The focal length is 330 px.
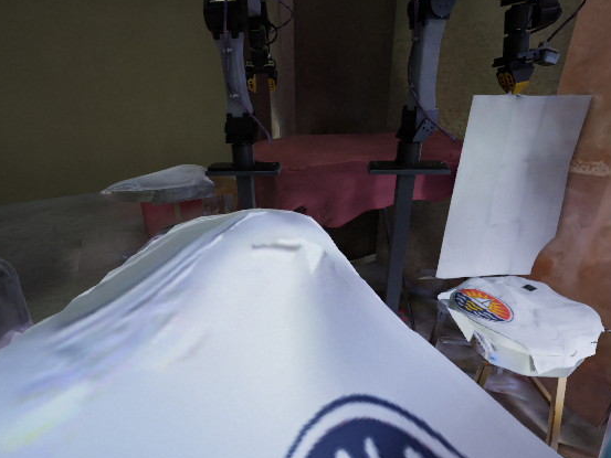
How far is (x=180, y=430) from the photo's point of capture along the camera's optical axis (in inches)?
4.76

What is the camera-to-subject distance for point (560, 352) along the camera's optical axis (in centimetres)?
81.5

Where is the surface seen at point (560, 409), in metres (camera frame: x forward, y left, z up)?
(0.973, -0.732, -0.524)

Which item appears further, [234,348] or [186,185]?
[186,185]

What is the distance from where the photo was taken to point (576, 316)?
36.78 inches

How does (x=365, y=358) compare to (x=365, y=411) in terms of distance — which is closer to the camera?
(x=365, y=411)

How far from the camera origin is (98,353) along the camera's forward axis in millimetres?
146

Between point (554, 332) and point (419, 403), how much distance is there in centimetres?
95.7

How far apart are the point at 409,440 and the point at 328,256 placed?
0.126m

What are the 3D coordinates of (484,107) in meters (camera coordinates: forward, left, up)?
(0.913, -0.481, 0.327)

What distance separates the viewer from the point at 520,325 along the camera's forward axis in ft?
2.946

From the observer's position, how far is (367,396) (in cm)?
14.7

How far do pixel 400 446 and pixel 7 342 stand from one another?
1.259 metres

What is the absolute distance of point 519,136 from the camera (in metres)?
0.973

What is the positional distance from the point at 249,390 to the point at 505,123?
1.047 meters

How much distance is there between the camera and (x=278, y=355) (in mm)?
160

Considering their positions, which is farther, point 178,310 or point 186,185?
point 186,185
